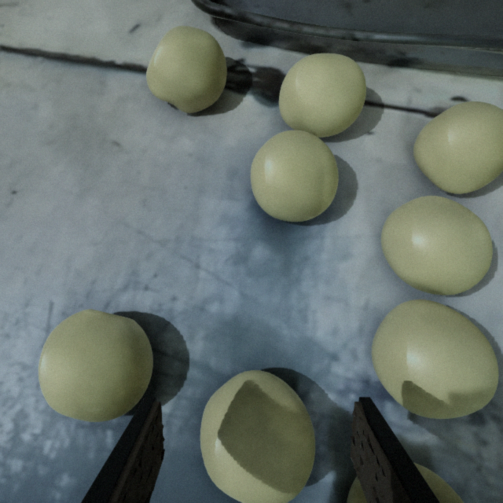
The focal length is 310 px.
1. what is distance of the raw dough ball at 332,97 to the camera
Measure in metres. No need to be exact.
0.20
2. How wide do my fingers need to spread to hold the dough ball at 287,176 (metres)? No need to be exact.
0.06
